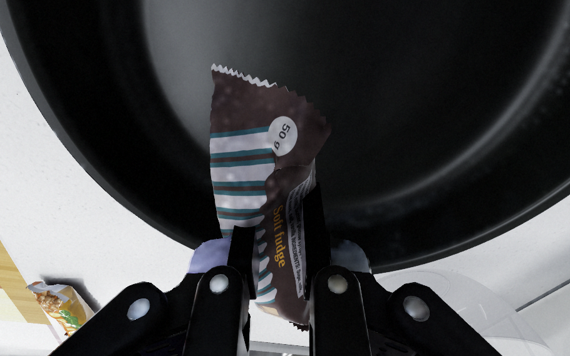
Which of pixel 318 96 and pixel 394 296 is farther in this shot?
pixel 318 96

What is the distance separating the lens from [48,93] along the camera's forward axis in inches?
4.62

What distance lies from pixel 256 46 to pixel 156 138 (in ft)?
0.30

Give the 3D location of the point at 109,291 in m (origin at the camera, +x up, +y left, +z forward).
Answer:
(-0.142, 0.220, 0.349)

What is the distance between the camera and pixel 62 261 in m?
0.30

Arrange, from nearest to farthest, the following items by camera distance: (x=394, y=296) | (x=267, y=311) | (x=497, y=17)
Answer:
(x=394, y=296) → (x=267, y=311) → (x=497, y=17)

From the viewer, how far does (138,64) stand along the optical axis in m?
0.16

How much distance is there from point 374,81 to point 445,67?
42 mm

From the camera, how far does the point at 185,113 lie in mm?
183

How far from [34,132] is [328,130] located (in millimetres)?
230

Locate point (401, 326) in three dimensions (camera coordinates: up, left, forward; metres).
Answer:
(-0.034, -0.027, 0.063)

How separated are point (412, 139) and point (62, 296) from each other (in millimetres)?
394

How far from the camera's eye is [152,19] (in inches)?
5.79

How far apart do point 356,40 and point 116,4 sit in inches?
5.05

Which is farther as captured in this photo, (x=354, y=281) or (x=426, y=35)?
(x=426, y=35)

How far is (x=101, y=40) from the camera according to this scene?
14.2cm

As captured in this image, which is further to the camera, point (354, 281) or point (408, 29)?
point (408, 29)

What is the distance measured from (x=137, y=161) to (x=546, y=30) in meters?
0.25

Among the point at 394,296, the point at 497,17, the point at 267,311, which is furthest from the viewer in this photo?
the point at 497,17

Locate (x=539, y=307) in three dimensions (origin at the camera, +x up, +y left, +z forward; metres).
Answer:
(-0.166, -0.327, 0.353)

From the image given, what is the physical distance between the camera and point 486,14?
0.14 m

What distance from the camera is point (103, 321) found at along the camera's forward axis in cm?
6.4

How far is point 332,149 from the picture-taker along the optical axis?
201 mm
